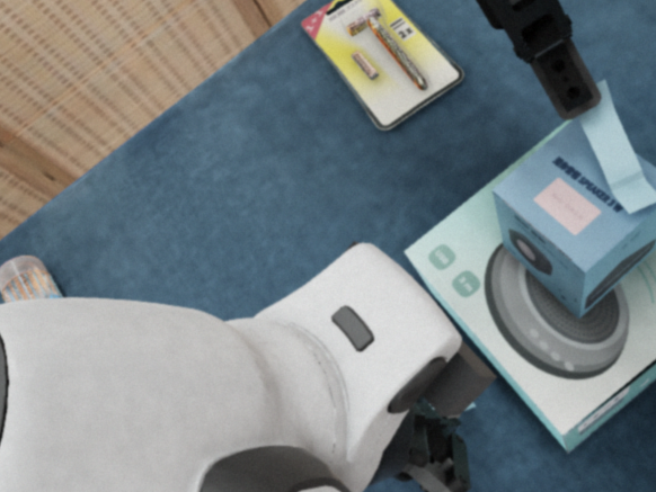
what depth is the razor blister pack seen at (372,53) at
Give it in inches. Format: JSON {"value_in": 25.2}
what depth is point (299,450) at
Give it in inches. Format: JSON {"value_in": 7.7}
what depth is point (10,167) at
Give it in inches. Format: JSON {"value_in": 42.6}
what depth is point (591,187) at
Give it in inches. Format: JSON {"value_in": 12.9}
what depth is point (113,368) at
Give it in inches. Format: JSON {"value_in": 6.2}
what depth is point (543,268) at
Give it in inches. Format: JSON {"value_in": 14.6}
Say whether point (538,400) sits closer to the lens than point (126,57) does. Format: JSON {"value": true}
